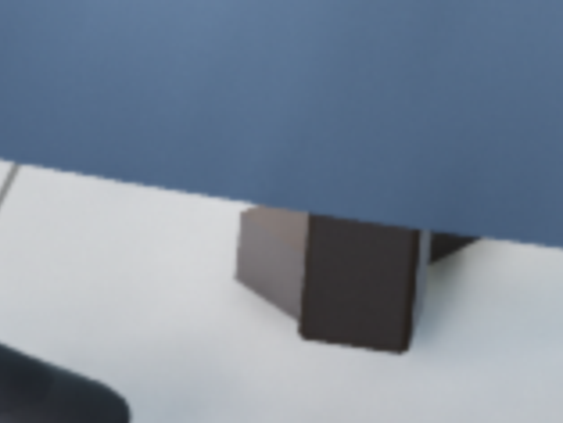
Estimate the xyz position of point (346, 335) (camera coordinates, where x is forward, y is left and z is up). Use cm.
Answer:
(253.5, -2.5, -4.7)

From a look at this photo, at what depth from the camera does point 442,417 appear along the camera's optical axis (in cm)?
249.6

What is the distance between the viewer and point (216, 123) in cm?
132.7

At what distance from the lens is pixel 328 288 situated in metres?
2.527

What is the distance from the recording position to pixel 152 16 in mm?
1322

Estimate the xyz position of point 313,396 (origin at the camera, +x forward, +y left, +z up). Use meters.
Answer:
(2.503, -0.012, -0.070)

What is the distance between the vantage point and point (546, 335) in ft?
8.405

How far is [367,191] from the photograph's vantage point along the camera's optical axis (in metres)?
1.328

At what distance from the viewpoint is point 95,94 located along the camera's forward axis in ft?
4.360

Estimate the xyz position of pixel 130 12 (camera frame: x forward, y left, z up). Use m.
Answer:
(1.322, 0.030, 0.040)

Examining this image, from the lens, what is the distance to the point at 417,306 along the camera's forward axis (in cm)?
254.3

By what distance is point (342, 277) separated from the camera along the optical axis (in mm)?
2524
